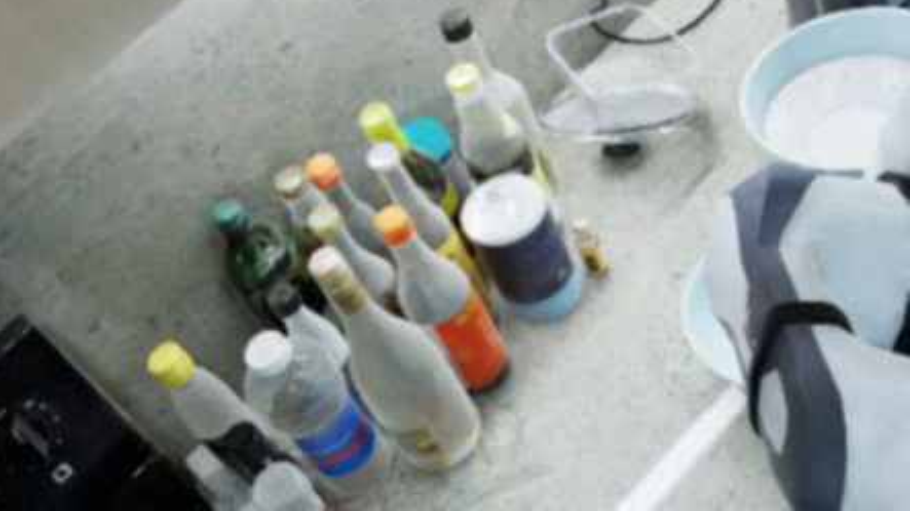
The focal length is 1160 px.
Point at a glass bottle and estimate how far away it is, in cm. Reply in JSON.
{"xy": [403, 409], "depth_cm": 104.6}
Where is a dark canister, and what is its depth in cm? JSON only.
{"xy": [524, 224], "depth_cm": 110.2}
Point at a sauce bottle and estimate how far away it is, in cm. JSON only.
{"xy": [473, 362], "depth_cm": 111.5}
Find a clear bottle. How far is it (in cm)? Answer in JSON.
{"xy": [358, 452], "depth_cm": 110.2}
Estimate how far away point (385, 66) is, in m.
1.214
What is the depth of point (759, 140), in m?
1.110
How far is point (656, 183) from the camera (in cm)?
125.4
